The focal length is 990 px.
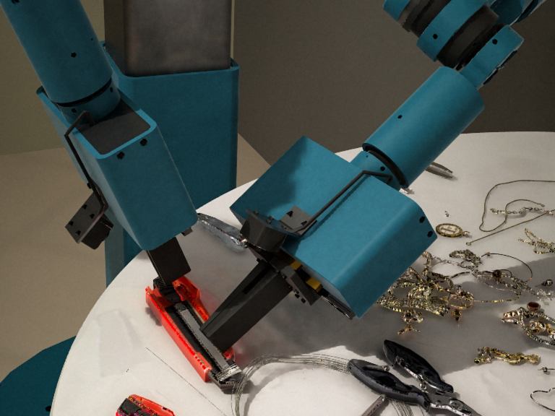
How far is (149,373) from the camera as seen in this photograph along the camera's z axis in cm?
72.6

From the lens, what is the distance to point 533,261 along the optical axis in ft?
2.94

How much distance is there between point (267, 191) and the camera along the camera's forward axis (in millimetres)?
765

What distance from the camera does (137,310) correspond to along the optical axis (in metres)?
0.80

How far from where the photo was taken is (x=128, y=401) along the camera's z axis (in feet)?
2.23

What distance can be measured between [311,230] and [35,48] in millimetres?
230

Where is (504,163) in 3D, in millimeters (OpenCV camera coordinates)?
(249, -49, 1087)

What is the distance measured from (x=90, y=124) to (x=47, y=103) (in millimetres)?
61

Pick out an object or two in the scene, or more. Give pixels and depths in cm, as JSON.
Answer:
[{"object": "black handled pliers", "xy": [419, 369], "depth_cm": 73.0}, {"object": "short gold chain bracelet", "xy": [518, 356], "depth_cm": 75.8}, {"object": "gray wire coil", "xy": [276, 361], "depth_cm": 72.8}, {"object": "rhinestone brooch", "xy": [416, 290], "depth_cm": 83.7}]

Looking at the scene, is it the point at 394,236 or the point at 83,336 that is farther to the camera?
the point at 83,336

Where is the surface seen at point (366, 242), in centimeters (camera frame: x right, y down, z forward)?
(6.1, 2.4, 68.8)

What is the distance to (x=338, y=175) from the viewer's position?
74.1 centimetres

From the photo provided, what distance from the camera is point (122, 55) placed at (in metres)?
1.10

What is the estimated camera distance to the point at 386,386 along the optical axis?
707 millimetres

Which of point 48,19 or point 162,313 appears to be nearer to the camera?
point 48,19

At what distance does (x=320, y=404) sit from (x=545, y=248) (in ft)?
1.06

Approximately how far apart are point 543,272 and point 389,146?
0.23 meters

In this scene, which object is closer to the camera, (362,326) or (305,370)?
(305,370)
